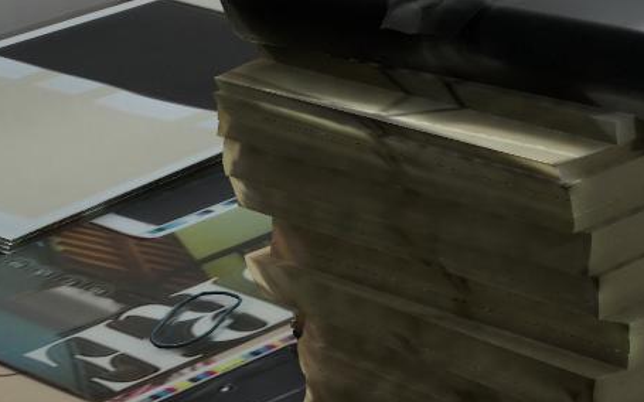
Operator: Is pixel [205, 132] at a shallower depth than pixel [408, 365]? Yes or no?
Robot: No
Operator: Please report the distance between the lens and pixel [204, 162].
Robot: 1.61 meters
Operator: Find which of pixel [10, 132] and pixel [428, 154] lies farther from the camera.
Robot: Pixel [10, 132]
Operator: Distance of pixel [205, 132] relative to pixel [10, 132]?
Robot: 0.14 meters
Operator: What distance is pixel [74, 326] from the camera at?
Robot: 1.40 meters
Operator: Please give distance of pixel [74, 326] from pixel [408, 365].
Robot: 0.50 meters
